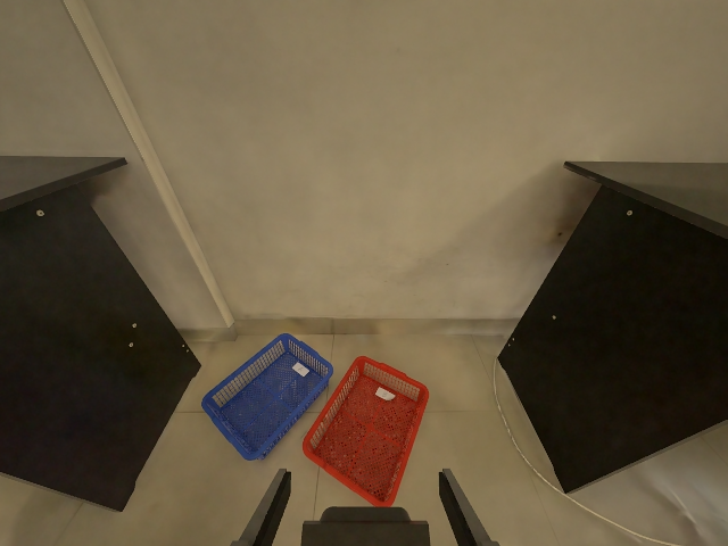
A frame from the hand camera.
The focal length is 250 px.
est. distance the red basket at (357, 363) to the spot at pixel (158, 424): 0.63 metres
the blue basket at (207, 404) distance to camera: 0.76 metres
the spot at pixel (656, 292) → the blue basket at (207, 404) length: 1.13 metres
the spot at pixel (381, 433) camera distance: 0.78 metres
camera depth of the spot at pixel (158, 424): 0.75 metres
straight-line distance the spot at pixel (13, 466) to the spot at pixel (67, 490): 0.14 metres
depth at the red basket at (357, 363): 0.88 metres
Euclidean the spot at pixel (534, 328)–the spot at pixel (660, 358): 0.33 metres
